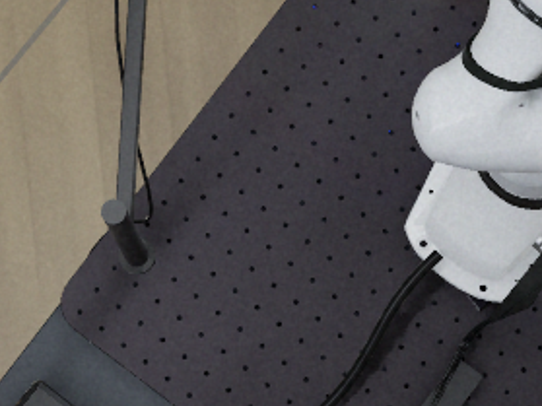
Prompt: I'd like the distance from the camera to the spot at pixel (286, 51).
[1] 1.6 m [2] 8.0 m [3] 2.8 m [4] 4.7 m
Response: 4

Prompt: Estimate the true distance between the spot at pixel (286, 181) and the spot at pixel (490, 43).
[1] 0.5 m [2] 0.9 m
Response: 1

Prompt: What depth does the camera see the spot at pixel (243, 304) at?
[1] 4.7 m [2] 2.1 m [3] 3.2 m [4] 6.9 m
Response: 1

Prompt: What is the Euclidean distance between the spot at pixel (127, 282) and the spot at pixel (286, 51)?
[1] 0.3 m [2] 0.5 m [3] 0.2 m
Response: 1

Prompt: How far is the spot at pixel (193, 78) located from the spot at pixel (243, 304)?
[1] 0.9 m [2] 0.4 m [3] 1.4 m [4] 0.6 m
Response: 1

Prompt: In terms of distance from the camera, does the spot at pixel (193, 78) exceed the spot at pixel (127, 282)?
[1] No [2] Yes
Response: 2

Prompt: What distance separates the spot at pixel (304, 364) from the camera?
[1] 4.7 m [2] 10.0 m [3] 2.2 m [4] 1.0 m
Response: 1

